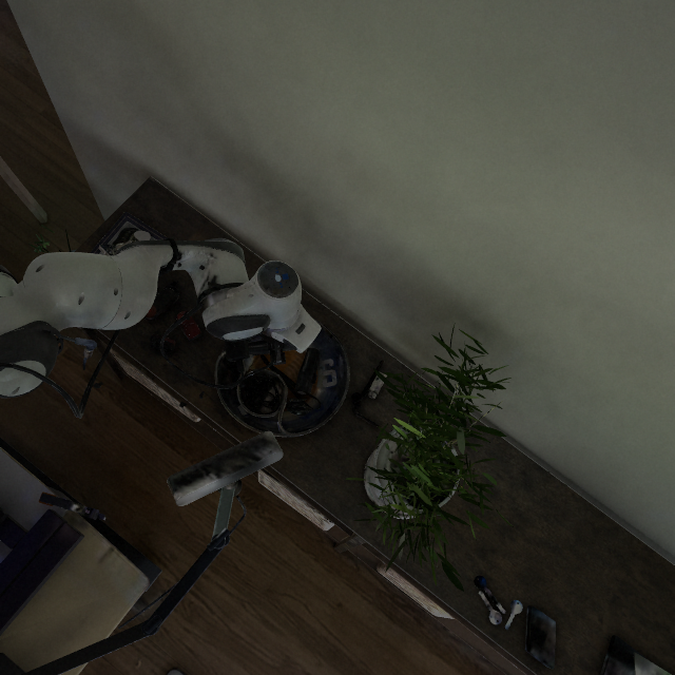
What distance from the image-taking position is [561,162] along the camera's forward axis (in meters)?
0.841

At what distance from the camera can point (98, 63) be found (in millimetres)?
1436

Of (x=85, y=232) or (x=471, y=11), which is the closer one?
(x=471, y=11)

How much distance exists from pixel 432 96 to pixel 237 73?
38.4 cm

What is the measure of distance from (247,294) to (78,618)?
733 mm

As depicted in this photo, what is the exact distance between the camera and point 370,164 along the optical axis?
1.099 metres

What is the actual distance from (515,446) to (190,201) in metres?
0.936

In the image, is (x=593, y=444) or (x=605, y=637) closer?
(x=593, y=444)

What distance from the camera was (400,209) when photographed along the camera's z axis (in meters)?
1.148

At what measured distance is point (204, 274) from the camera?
1.256 metres

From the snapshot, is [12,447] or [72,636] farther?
[12,447]

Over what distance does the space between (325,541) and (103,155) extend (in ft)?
4.194

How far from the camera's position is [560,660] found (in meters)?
1.466

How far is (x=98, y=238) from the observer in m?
1.665

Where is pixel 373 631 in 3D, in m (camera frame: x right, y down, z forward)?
(0.108, 0.871, 2.159)

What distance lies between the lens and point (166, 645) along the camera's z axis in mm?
2094

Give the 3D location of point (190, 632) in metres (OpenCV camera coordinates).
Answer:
(-0.427, 0.855, 2.112)

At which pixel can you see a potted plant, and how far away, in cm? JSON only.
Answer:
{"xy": [408, 476], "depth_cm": 124.2}
